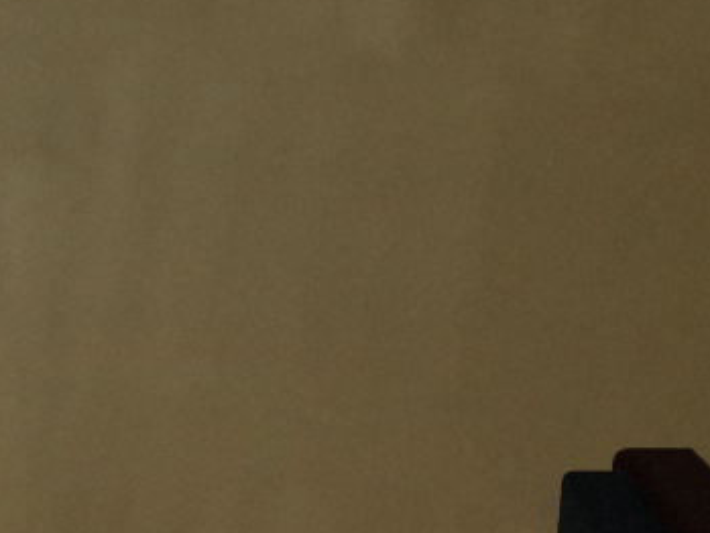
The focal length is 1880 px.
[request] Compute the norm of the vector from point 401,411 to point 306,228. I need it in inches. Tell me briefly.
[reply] Looks like 1.3 inches.
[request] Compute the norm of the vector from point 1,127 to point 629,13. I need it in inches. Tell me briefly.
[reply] Looks like 3.6 inches.
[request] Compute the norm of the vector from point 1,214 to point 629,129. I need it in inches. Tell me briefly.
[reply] Looks like 3.7 inches.
